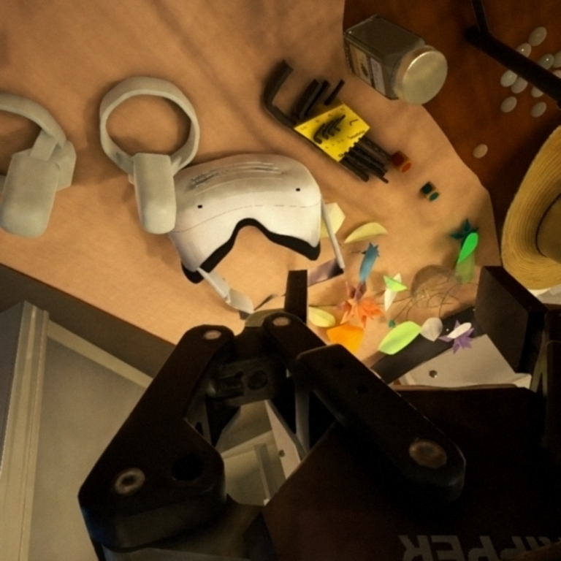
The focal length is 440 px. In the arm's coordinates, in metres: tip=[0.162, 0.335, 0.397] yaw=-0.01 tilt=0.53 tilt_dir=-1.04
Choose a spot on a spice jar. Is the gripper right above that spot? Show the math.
Spice jar: pixel (407, 72)
Where the gripper would land: (228, 12)
Offset right in the image ~ 0.120 m
Offset up in the image ~ -0.028 m
Image right, in the arm's axes = (cos(yaw), sin(yaw)) = (cos(-0.01), sin(-0.01)) = (1.000, -0.010)
Image up, in the arm's axes = (-sin(yaw), cos(yaw)) = (0.010, 1.000)
Move = offset right * image right + offset up * image up = 0.120 * (1.000, -0.010) + (-0.028) * (0.010, 1.000) = (0.120, -0.029) m
Target = tip + move = (0.162, 0.335) + (0.120, -0.029) = (0.282, 0.306) m
Distance to move = sqrt(0.120**2 + (-0.029)**2) = 0.123 m
Lined up (within 0.02 m)? 0.123 >= 0.02, so no
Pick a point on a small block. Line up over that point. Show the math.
Small block: pixel (402, 166)
Where the gripper would land: (228, 12)
Offset right in the image ~ 0.181 m
Offset up in the image ~ -0.181 m
Image right, in the arm's axes = (cos(yaw), sin(yaw)) = (cos(-0.01), sin(-0.01)) = (1.000, -0.010)
Image up, in the arm's axes = (-sin(yaw), cos(yaw)) = (0.010, 1.000)
Move = offset right * image right + offset up * image up = 0.181 * (1.000, -0.010) + (-0.181) * (0.010, 1.000) = (0.179, -0.183) m
Target = tip + move = (0.162, 0.335) + (0.179, -0.183) = (0.341, 0.152) m
Distance to move = sqrt(0.179**2 + (-0.183)**2) = 0.256 m
Lined up before the move (within 0.02 m)? 0.256 >= 0.02, so no
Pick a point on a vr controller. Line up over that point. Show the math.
Vr controller: pixel (157, 219)
Where the gripper would land: (228, 12)
Offset right in the image ~ -0.099 m
Offset up in the image ~ -0.102 m
Image right, in the arm's axes = (cos(yaw), sin(yaw)) = (cos(-0.01), sin(-0.01)) = (1.000, -0.010)
Image up, in the arm's axes = (-sin(yaw), cos(yaw)) = (0.010, 1.000)
Move = offset right * image right + offset up * image up = -0.099 * (1.000, -0.010) + (-0.102) * (0.010, 1.000) = (-0.100, -0.101) m
Target = tip + move = (0.162, 0.335) + (-0.100, -0.101) = (0.062, 0.234) m
Distance to move = sqrt((-0.100)**2 + (-0.101)**2) = 0.142 m
Lined up before the move (within 0.02 m)? 0.142 >= 0.02, so no
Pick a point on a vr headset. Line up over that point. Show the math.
Vr headset: pixel (284, 202)
Where the gripper would land: (228, 12)
Offset right in the image ~ 0.018 m
Offset up in the image ~ -0.143 m
Image right, in the arm's axes = (cos(yaw), sin(yaw)) = (cos(-0.01), sin(-0.01)) = (1.000, -0.010)
Image up, in the arm's axes = (-sin(yaw), cos(yaw)) = (0.010, 1.000)
Move = offset right * image right + offset up * image up = 0.018 * (1.000, -0.010) + (-0.143) * (0.010, 1.000) = (0.017, -0.143) m
Target = tip + move = (0.162, 0.335) + (0.017, -0.143) = (0.179, 0.192) m
Distance to move = sqrt(0.017**2 + (-0.143)**2) = 0.144 m
Lined up before the move (within 0.02 m)? 0.144 >= 0.02, so no
